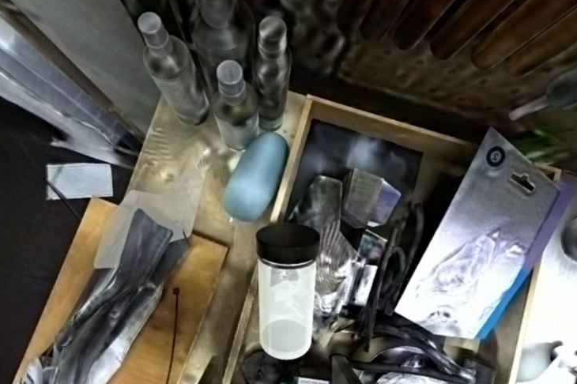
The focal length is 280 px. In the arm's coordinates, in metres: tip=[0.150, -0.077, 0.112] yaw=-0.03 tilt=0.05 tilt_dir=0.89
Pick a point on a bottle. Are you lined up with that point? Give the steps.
Bottle: at (270, 105)
Going straight down, the gripper lands at: (272, 333)
Offset right in the image ≈ -0.002 m
Offset up in the image ≈ 0.190 m
Image right, in the arm's axes = (cos(yaw), sin(yaw)) = (cos(-0.03), sin(-0.03)) = (1.000, -0.030)
Image up, in the arm's axes = (-sin(yaw), cos(yaw)) = (0.030, 1.000)
Move = offset right × image right + offset up × image up = -0.002 × (1.000, -0.030) + 0.190 × (0.030, 1.000) = (0.004, 0.190) m
Target = tip + move = (0.150, -0.077) + (0.004, 0.190) = (0.154, 0.113) m
Distance to move = √(0.004² + 0.190²) = 0.190 m
Lined up (within 0.02 m)? 0.190 ≥ 0.02, so no
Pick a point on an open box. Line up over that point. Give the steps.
Open box: at (443, 152)
Going straight down, the gripper lands at: (272, 333)
Offset right in the image ≈ 0.169 m
Offset up in the image ≈ 0.164 m
Image right, in the arm's axes = (cos(yaw), sin(yaw)) = (cos(-0.03), sin(-0.03)) = (1.000, -0.030)
Image up, in the arm's axes = (-sin(yaw), cos(yaw)) = (0.030, 1.000)
Move = offset right × image right + offset up × image up = 0.169 × (1.000, -0.030) + 0.164 × (0.030, 1.000) = (0.174, 0.159) m
Target = tip + move = (0.150, -0.077) + (0.174, 0.159) = (0.324, 0.082) m
Distance to move = √(0.174² + 0.159²) = 0.236 m
Lined up to begin with (within 0.02 m)? 0.236 ≥ 0.02, so no
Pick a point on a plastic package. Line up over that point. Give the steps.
Plastic package: at (86, 365)
Going straight down, the gripper lands at: (272, 333)
Offset right in the image ≈ -0.156 m
Offset up in the image ≈ -0.029 m
Image right, in the arm's axes = (cos(yaw), sin(yaw)) = (cos(-0.03), sin(-0.03)) = (1.000, -0.030)
Image up, in the arm's axes = (-sin(yaw), cos(yaw)) = (0.030, 1.000)
Move = offset right × image right + offset up × image up = -0.156 × (1.000, -0.030) + (-0.029) × (0.030, 1.000) = (-0.157, -0.024) m
Target = tip + move = (0.150, -0.077) + (-0.157, -0.024) = (-0.007, -0.101) m
Distance to move = √((-0.157)² + (-0.024)²) = 0.159 m
Lined up to begin with (within 0.02 m)? 0.159 ≥ 0.02, so no
